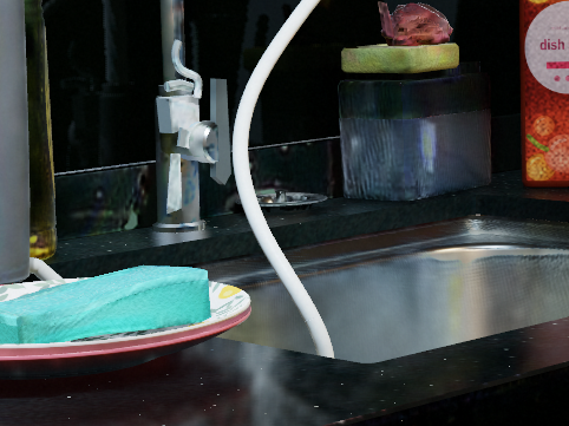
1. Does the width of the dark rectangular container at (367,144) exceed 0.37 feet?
Nope.
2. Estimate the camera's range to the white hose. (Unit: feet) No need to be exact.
4 feet.
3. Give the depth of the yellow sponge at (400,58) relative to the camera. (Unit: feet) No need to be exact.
5 feet.
